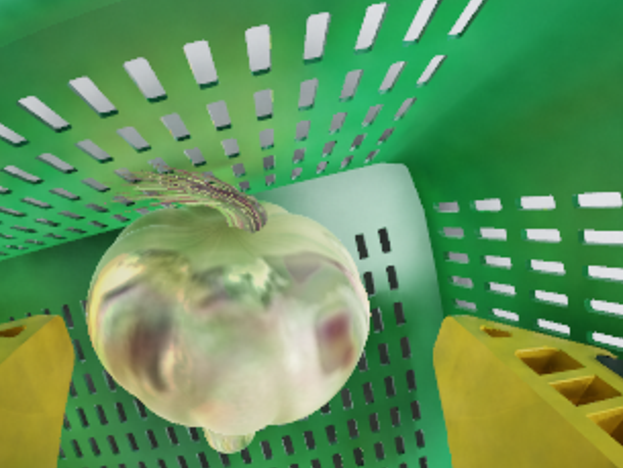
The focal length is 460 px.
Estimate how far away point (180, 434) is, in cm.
14.0
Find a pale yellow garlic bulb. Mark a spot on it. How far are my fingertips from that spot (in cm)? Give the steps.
Where the fingertips would meet: at (252, 339), depth ≈ 9.8 cm
Pale yellow garlic bulb: at (258, 285), depth ≈ 8.2 cm
Forward = object depth - fingertip depth = 8.2 - 9.8 = -1.6 cm
Right of the fingertips ≈ 0.2 cm
Down from the fingertips ≈ -1.4 cm
Straight-line distance = √(forward² + right² + down²) = √((-1.6)² + 0.2² + (-1.4)²) = 2.1 cm
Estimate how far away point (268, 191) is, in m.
0.136
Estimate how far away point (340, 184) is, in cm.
13.6
